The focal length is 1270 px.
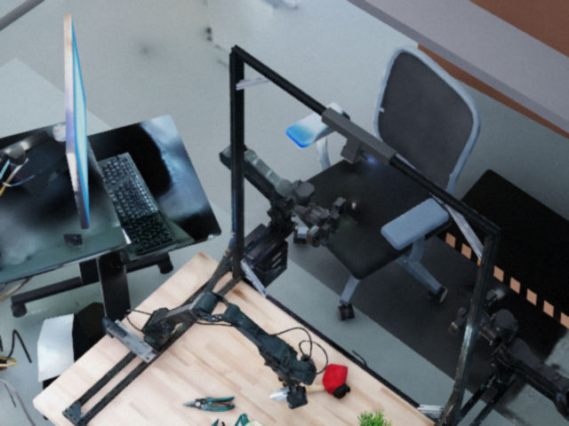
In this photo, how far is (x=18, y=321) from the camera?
511.7 cm

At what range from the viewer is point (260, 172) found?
4.173 m

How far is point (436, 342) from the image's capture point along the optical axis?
5.110 metres

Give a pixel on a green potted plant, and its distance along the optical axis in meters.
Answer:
(375,421), 3.768 meters

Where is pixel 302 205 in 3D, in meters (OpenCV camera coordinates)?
(0.059, -0.024, 4.097)

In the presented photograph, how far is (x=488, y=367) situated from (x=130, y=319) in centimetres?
163.6

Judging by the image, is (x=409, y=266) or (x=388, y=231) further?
(x=409, y=266)

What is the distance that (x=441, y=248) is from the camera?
5395 millimetres

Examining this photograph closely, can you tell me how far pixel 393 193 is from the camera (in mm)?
5023

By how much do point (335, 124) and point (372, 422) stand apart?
103.1 cm

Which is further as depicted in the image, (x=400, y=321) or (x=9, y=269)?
(x=400, y=321)

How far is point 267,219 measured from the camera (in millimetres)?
5463

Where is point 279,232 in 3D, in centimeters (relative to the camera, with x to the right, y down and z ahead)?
(-1.7, 6.5, 428.6)

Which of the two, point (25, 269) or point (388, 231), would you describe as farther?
point (388, 231)

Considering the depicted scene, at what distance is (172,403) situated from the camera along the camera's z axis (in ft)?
12.884

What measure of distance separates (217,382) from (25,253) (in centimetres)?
75.1

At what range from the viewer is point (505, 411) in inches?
194.00

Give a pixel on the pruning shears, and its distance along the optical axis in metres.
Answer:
(198, 405), 3.910 metres

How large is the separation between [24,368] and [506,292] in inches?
78.27
